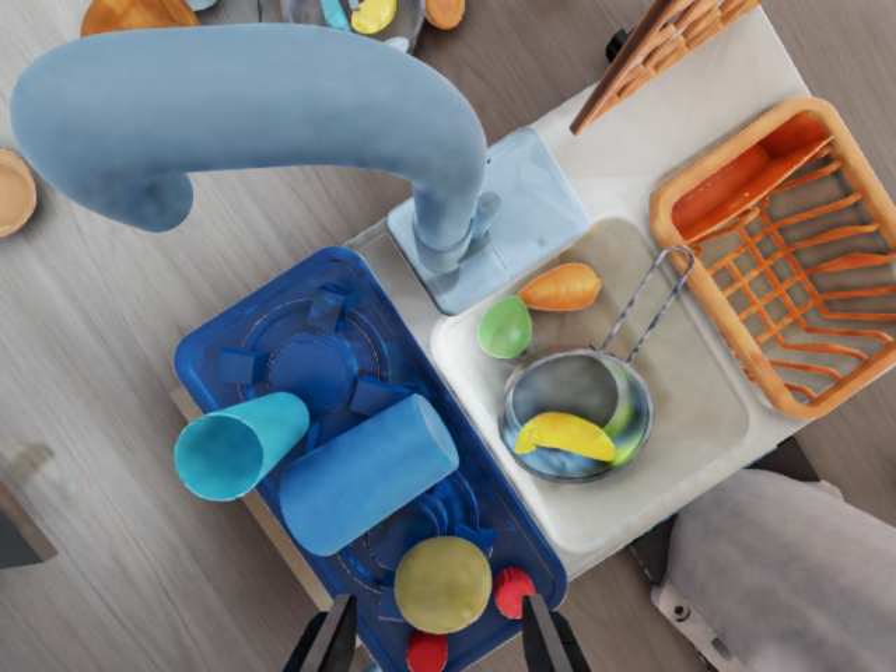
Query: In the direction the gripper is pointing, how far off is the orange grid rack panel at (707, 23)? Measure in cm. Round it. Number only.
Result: 2
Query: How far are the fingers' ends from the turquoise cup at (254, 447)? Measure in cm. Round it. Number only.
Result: 11
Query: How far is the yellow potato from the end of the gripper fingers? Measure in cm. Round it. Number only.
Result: 2
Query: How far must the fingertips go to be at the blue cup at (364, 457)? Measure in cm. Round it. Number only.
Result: 7
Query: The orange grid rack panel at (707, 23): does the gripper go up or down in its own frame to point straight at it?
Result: up
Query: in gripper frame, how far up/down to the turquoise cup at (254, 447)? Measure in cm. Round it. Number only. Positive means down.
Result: -6
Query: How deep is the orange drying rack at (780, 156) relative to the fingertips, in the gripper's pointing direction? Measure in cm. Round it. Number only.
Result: 7
